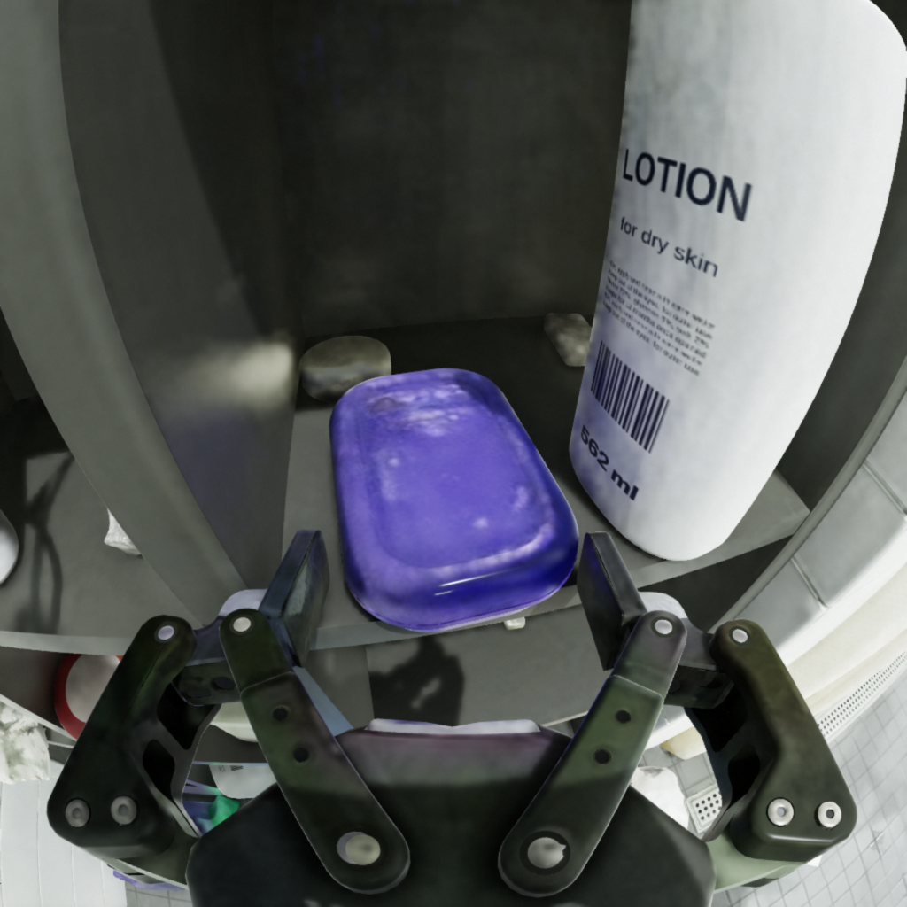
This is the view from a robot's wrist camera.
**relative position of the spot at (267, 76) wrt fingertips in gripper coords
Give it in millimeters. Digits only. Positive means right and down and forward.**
(-87, -185, 87)

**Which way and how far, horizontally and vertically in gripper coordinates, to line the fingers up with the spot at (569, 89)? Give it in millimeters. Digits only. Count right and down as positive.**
(66, -194)

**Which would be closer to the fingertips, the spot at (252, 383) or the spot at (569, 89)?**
spot at (252, 383)

